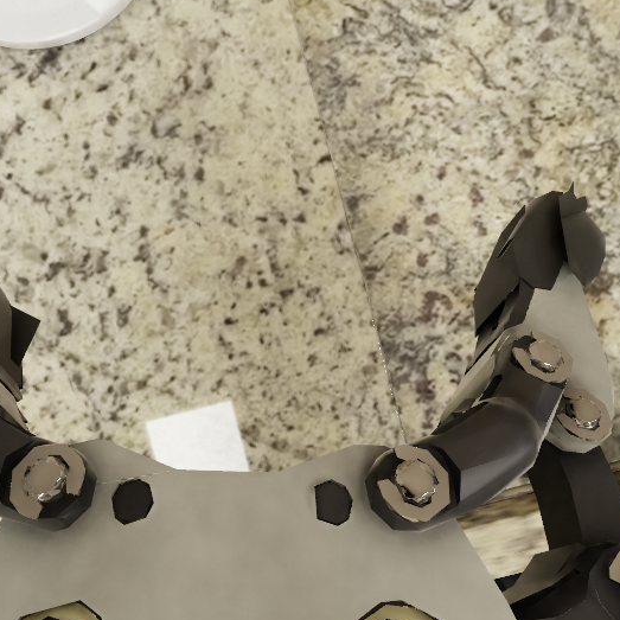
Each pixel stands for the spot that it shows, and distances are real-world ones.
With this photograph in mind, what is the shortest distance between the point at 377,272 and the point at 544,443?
25.5 cm

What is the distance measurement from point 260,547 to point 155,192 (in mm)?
271

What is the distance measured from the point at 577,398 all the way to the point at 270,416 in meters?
0.245

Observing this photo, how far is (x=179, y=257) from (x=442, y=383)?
19.3cm

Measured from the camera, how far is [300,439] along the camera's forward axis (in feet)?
1.058

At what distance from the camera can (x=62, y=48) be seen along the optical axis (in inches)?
11.06

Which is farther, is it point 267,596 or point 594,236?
point 594,236

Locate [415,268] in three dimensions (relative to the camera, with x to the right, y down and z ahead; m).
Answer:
(0.065, -0.030, 0.346)

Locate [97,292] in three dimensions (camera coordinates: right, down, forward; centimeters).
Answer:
(-13.6, -1.2, 29.7)

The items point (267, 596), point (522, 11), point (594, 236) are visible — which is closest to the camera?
point (267, 596)

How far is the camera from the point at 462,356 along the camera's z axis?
35.5cm

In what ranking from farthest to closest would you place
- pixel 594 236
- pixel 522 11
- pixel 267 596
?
1. pixel 522 11
2. pixel 594 236
3. pixel 267 596

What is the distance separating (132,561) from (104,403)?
26.9 cm

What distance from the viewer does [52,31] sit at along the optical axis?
0.269 metres

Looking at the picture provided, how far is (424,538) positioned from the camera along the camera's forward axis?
0.222 ft

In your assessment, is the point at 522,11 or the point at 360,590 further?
the point at 522,11

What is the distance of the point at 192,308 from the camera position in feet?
1.005

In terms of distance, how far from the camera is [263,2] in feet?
0.968

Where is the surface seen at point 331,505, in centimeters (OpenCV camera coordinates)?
(0.2, 2.5, 6.8)

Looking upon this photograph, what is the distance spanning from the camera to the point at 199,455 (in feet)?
1.034

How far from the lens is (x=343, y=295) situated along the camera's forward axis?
31.8 cm

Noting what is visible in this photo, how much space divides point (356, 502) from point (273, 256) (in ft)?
0.822
